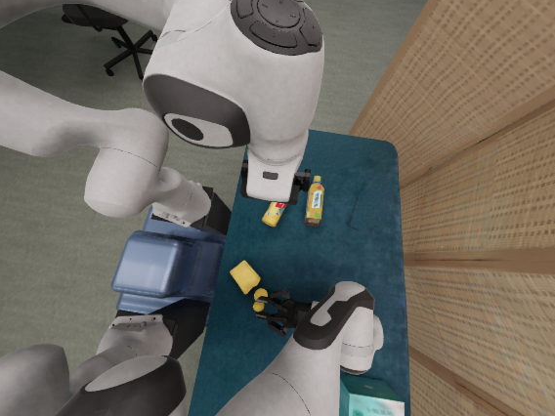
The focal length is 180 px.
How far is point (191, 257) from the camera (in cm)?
77.7
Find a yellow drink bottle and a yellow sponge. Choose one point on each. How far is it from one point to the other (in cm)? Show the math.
Yellow drink bottle: pixel (310, 216), depth ≈ 69.3 cm
Yellow sponge: pixel (243, 270), depth ≈ 66.4 cm
Gap across the image ≈ 31.4 cm
Depth gap = 69.3 - 66.4 = 2.9 cm
Total distance = √(gap across the image² + depth gap²) = √(31.4² + 2.9²) = 31.5 cm
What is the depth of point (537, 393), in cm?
48.4
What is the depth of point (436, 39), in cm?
67.5
